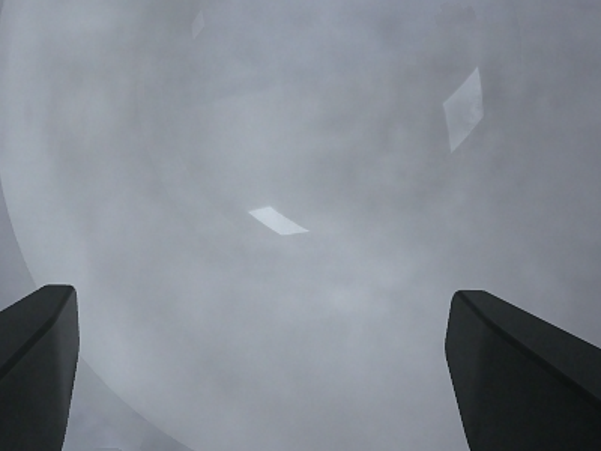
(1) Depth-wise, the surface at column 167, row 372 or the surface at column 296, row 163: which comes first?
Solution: Going with the surface at column 167, row 372.
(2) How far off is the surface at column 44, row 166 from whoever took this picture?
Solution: The camera is 19.2 centimetres from the surface at column 44, row 166.
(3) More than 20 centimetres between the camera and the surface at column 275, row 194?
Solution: yes
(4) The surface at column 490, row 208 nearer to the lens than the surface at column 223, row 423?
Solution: no
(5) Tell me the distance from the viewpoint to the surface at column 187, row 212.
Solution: 25.7 centimetres or so.
